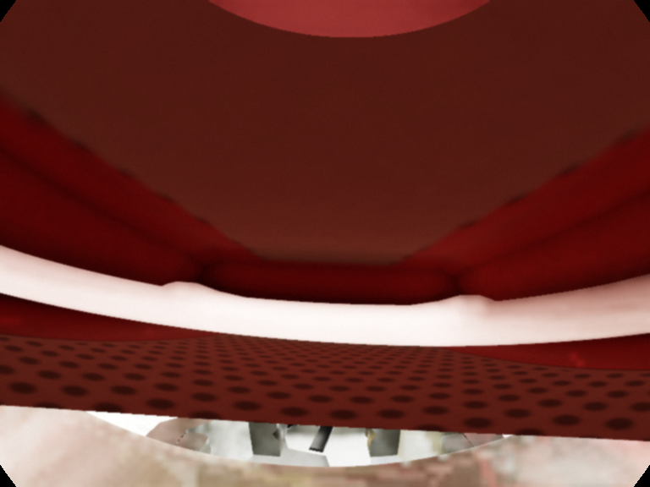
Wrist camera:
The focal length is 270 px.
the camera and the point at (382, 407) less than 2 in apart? yes
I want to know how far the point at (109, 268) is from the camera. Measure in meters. 0.04
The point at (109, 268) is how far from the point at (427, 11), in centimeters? 11
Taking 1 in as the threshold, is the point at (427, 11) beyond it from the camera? yes
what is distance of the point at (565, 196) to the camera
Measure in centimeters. 3
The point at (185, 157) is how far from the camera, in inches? 1
